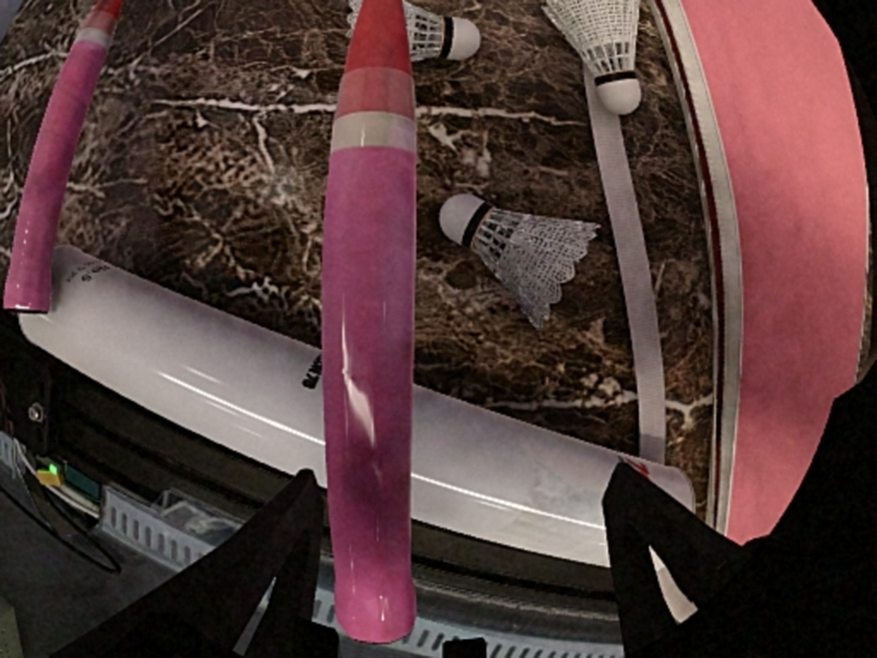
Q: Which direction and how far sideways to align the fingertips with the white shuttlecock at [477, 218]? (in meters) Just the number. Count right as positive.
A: 0.013
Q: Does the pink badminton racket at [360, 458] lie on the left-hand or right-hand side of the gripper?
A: left
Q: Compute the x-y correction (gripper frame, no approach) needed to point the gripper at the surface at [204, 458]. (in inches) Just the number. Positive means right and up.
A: [-6.1, -4.3]
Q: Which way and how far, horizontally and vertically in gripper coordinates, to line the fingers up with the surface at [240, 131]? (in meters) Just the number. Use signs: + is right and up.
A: [-0.127, 0.076]
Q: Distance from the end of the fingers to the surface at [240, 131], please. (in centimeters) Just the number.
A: 24.4
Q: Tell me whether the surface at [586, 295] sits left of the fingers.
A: Nope
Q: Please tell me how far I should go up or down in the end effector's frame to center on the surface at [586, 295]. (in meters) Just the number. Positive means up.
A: -0.019
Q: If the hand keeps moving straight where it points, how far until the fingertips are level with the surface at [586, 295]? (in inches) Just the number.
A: 6.2
